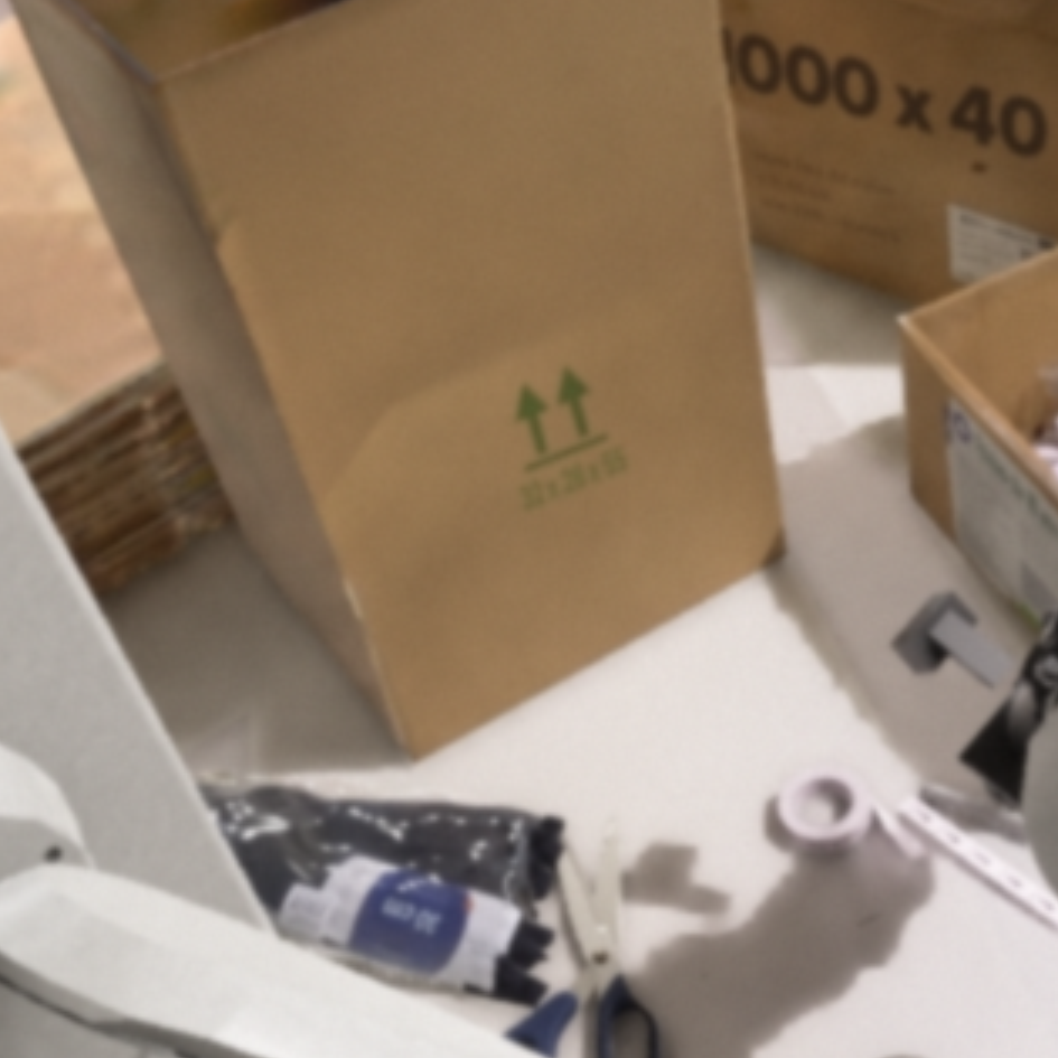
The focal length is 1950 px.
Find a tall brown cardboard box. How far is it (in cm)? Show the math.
Location: (512, 481)
Edges: (161, 351), (731, 105)
Span in the image = √((731 − 161)² + (351 − 105)²) = 621 px
Actual span ≈ 42.4 cm
Distance = focal length × actual span / span in the image = 1950 × 42.4 / 621 = 133.1 cm
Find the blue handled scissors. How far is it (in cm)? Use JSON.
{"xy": [602, 921], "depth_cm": 128.1}
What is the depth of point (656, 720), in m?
1.393
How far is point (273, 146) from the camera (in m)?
1.053
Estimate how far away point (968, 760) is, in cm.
110.4
